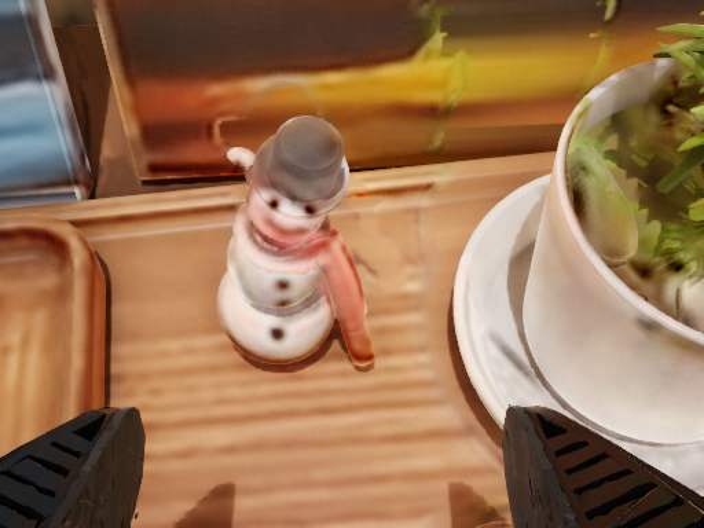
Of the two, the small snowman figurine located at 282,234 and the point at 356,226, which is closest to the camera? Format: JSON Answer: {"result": "small snowman figurine located at 282,234"}
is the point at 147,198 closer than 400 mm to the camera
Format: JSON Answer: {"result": true}
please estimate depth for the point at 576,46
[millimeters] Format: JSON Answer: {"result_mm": 205}
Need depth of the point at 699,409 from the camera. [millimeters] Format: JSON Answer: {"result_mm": 149}
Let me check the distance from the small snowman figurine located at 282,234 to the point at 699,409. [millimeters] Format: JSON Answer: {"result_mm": 89}
